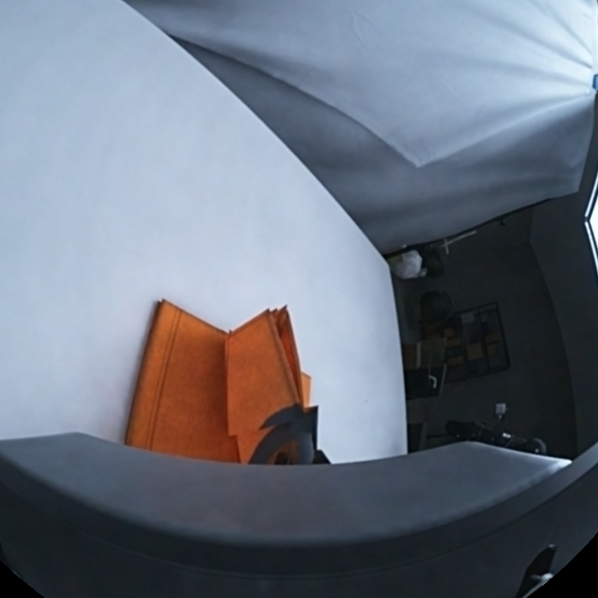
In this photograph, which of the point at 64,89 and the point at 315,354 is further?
the point at 315,354

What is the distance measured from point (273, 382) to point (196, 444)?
0.321ft

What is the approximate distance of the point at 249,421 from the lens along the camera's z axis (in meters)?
0.180

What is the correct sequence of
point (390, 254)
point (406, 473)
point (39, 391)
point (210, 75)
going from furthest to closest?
point (390, 254), point (210, 75), point (39, 391), point (406, 473)

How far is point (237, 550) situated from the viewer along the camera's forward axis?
1.3cm

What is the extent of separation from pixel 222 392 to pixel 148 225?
16.1cm

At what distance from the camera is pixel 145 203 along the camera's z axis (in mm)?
213

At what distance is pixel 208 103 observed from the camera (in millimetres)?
307

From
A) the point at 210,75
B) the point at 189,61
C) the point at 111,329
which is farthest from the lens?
the point at 210,75

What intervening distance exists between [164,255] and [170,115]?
0.171 m

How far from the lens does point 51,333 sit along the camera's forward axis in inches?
5.22

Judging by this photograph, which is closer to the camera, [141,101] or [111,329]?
[111,329]

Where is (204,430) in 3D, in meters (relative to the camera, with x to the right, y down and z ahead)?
(-0.077, 0.113, 0.212)

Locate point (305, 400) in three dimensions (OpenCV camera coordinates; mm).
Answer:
(9, 124, 334)

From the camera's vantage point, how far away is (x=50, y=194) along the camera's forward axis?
13.7 cm

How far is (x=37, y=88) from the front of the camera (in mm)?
111

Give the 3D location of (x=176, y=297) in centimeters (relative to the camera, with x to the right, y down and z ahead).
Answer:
(-10.6, 0.0, 22.9)

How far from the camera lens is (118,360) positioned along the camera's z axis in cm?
17.2

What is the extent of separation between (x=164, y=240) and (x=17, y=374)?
16.6 cm

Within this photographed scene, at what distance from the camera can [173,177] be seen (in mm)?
244

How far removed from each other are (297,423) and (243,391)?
0.201 ft

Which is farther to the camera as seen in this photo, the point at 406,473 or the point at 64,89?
the point at 64,89

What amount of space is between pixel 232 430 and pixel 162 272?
14.0 centimetres
